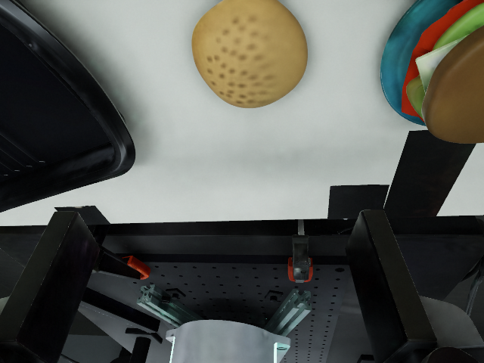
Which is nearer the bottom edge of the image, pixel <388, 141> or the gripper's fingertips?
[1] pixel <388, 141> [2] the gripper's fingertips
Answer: [2]
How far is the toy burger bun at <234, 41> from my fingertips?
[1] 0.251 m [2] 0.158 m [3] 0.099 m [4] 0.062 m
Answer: [3]
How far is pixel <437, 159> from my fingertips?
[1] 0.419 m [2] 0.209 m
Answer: [2]
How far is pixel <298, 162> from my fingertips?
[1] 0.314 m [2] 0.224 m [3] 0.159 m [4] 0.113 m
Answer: [3]
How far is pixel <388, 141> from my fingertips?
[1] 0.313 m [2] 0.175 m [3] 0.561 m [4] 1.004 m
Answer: [2]
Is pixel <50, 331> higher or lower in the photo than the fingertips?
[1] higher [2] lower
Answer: [2]
